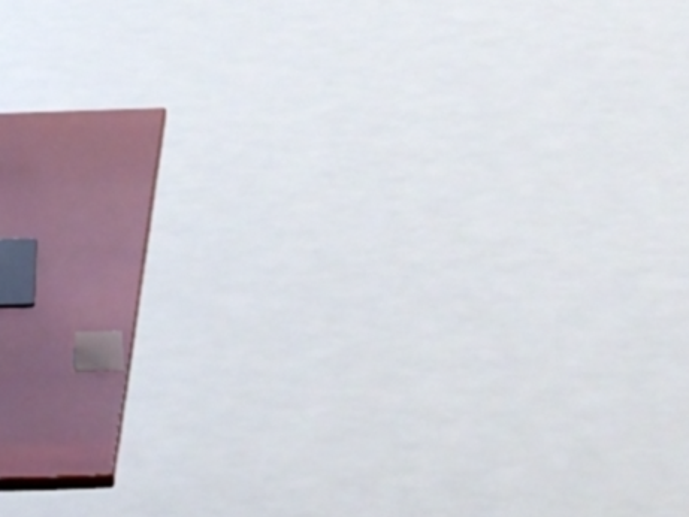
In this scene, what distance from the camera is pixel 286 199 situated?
371.8 cm

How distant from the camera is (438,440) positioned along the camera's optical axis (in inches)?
128.65

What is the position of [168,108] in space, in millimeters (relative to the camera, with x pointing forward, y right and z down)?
(3929, -156, -133)

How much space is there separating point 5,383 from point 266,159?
5.444 ft

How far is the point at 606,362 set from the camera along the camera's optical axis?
11.116ft

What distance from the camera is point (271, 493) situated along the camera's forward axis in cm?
319.2

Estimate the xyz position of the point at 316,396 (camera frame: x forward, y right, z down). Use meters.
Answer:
(3.346, -0.021, 0.104)

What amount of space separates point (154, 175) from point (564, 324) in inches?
42.90

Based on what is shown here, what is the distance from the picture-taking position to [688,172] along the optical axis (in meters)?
3.75

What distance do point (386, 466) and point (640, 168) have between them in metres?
0.62

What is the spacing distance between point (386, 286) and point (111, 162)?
112.7cm

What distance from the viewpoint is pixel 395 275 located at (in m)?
3.56

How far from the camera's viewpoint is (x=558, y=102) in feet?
12.83

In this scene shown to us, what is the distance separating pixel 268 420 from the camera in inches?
130.26

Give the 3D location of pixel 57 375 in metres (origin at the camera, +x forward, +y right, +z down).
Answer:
(2.162, -0.140, 0.057)

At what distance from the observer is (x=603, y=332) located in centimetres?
344.1
